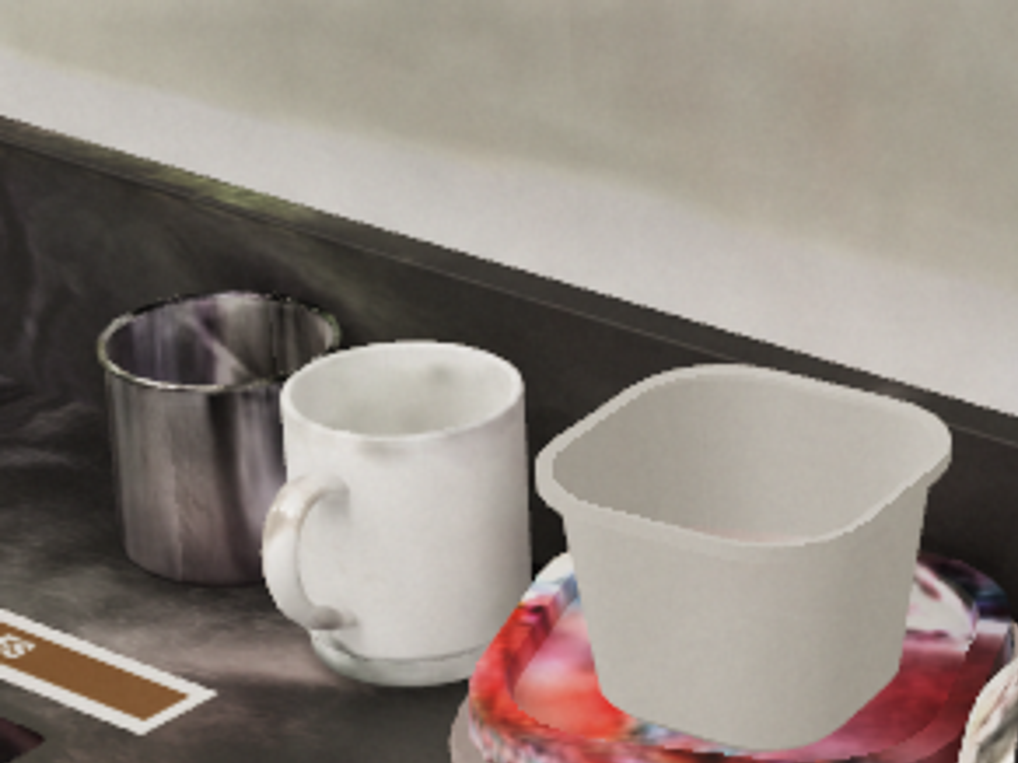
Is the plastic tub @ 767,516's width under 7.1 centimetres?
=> no
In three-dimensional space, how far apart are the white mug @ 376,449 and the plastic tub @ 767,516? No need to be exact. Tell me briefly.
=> I'd say 13 centimetres.
